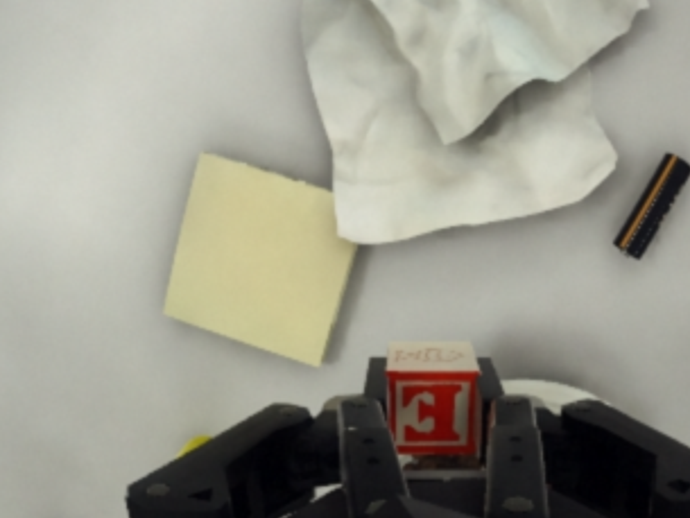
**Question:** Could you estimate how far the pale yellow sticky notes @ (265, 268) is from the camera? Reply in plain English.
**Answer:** In camera coordinates, the pale yellow sticky notes @ (265, 268) have a depth of 27.3 centimeters.

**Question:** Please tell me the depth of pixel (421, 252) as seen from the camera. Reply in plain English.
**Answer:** The range from the camera to pixel (421, 252) is 27.6 centimeters.

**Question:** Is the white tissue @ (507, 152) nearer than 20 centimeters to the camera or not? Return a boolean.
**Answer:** False

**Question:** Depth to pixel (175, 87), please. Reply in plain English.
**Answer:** The distance from the camera to pixel (175, 87) is 27.6 centimeters.

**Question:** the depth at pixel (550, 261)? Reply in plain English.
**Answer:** Pixel (550, 261) is at a depth of 27.0 centimeters.

